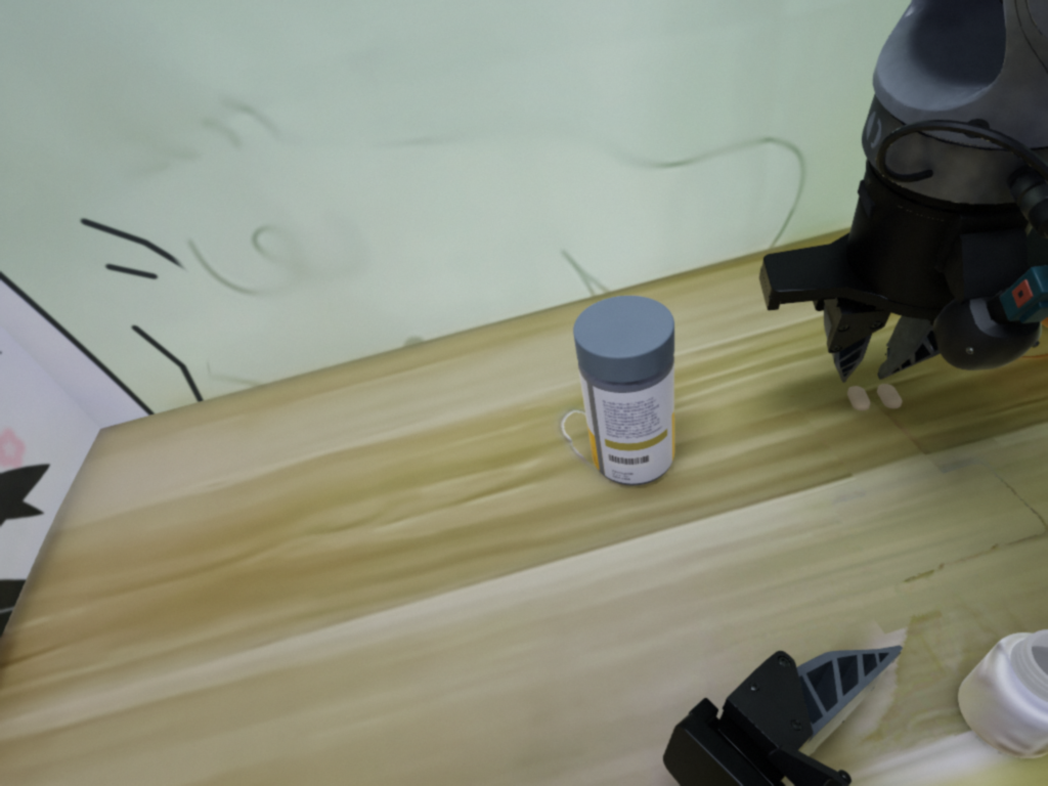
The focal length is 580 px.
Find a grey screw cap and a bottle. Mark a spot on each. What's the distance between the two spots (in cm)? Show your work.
Grey screw cap: pixel (626, 350), depth ≈ 28.3 cm
Bottle: pixel (626, 450), depth ≈ 32.9 cm
Gap across the image ≈ 5.4 cm
Depth gap = 32.9 - 28.3 = 4.6 cm
Total distance = sqrt(gap across the image^2 + depth gap^2) = sqrt(5.4^2 + 4.6^2) = 7.1 cm
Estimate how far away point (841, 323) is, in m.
0.29
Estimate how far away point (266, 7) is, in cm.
31.9
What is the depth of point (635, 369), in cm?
28.6
